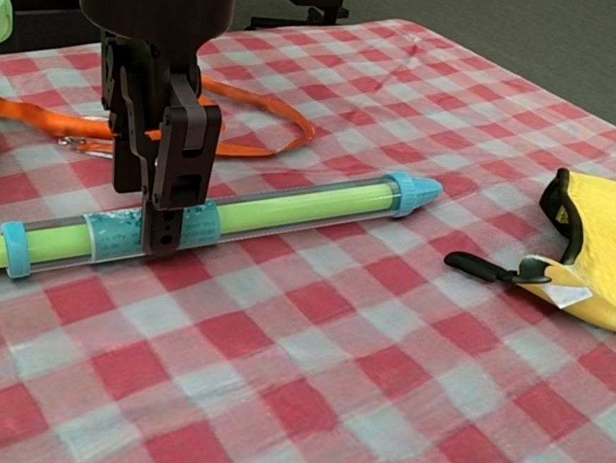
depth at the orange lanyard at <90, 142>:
0.493m
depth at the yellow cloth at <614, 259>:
0.448m
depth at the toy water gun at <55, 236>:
0.366m
